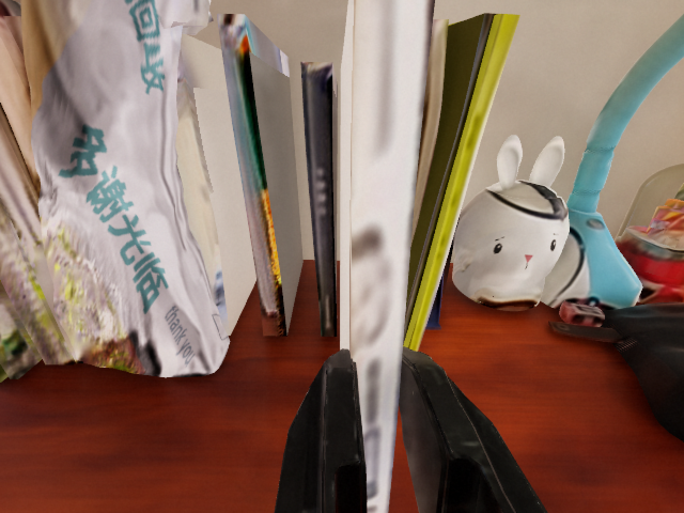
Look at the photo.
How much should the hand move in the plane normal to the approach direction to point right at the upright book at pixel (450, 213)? Lining the jaws up with the upright book at pixel (450, 213) requires a translation of 6.6 centimetres to the right and 3.1 centimetres up.
